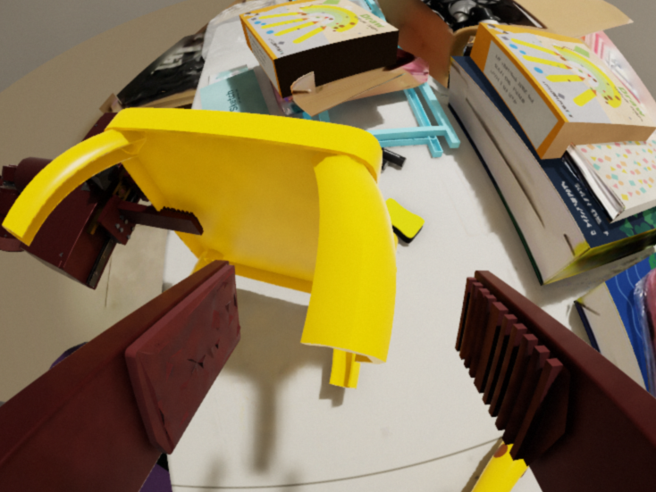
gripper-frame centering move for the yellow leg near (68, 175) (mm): left 135 / up 40
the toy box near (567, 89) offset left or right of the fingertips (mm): right 243
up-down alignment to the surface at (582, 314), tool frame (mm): down 122
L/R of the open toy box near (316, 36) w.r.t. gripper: left
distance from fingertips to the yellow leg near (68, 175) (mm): 147
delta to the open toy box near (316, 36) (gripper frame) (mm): left 47 / up 216 / forward 345
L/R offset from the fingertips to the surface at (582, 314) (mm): right 279
